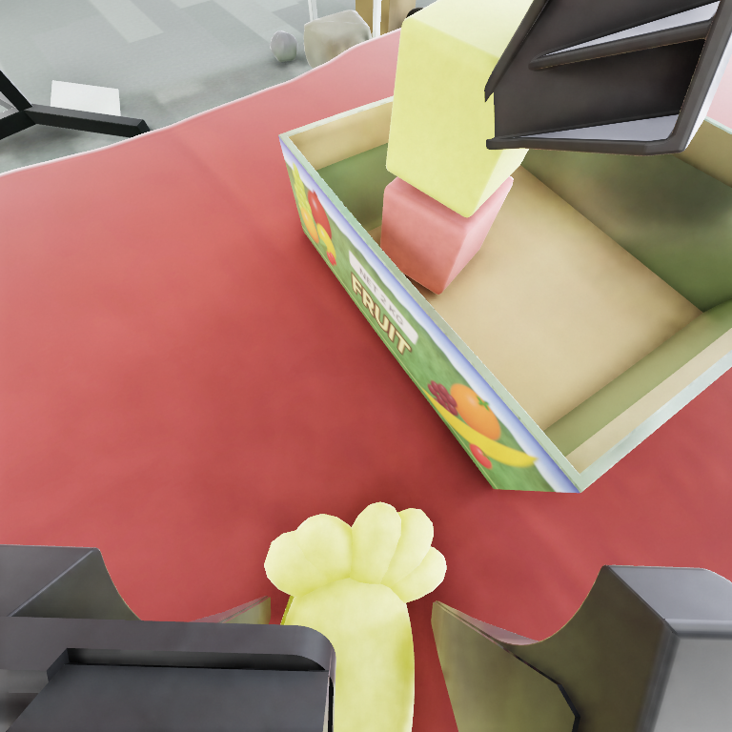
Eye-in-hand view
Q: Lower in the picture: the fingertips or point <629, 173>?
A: The fingertips.
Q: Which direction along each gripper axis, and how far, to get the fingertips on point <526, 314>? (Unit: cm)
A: Right: 12.8 centimetres, up: 13.5 centimetres and forward: 10.5 centimetres.
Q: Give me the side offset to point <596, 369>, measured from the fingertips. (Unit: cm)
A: Right: 16.7 centimetres.
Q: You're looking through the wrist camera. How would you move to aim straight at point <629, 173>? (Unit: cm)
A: Right: 21.8 centimetres and up: 24.5 centimetres.
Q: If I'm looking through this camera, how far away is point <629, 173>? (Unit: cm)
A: Around 22.3 centimetres.
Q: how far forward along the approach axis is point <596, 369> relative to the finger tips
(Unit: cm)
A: Around 8.2 centimetres.
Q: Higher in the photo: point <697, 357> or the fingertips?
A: Point <697, 357>.
